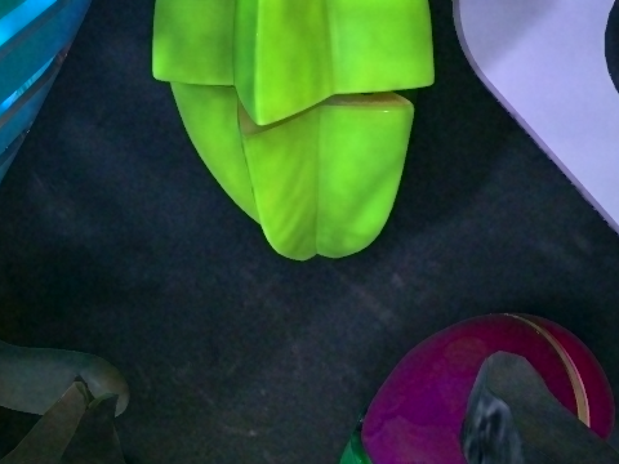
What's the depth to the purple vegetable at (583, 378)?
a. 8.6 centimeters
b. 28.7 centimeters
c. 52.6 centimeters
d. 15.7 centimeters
d. 15.7 centimeters
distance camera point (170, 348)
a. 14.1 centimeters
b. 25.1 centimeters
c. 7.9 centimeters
b. 25.1 centimeters
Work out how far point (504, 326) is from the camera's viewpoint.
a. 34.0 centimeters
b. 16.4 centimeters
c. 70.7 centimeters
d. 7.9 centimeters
b. 16.4 centimeters
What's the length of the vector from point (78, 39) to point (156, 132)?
3.1 centimeters.
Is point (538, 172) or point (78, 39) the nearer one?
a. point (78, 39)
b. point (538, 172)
b. point (538, 172)
